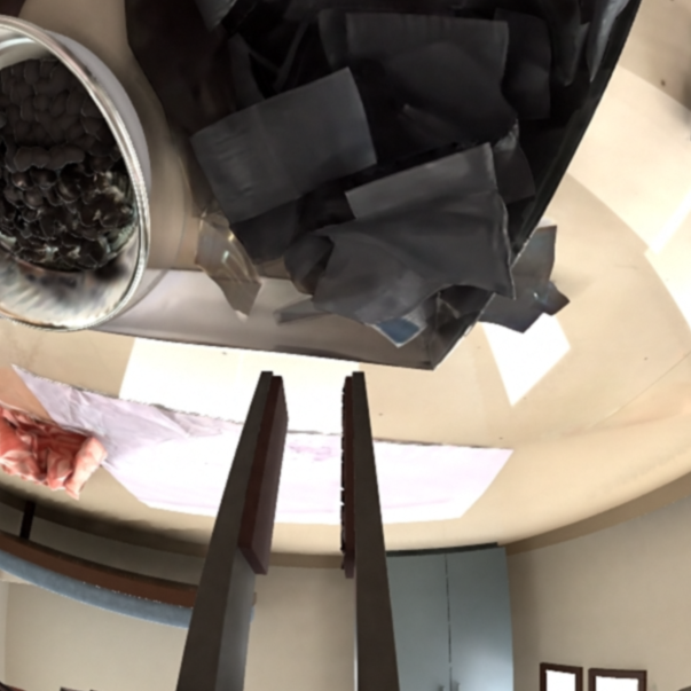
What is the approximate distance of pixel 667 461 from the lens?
2.529ft

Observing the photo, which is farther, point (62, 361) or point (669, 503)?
point (669, 503)

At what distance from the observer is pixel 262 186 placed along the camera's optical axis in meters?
0.134

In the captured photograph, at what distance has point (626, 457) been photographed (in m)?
0.655

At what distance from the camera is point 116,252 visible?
0.208m

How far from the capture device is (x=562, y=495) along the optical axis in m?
0.916

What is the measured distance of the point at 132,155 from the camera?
11.6 cm

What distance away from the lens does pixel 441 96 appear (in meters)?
0.104

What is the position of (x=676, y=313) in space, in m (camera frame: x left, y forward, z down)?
(-0.330, 0.260, -0.034)

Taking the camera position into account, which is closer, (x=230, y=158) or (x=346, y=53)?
(x=346, y=53)

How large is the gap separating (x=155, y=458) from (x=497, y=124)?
2.194ft

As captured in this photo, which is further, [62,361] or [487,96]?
[62,361]

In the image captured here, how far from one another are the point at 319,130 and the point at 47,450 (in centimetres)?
70.9

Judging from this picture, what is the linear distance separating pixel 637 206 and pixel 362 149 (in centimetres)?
20.0

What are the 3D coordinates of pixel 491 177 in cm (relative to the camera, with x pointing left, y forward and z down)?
(-4.6, 10.1, -5.3)

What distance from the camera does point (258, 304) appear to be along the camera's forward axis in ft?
0.776

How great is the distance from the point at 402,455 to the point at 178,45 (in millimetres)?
526
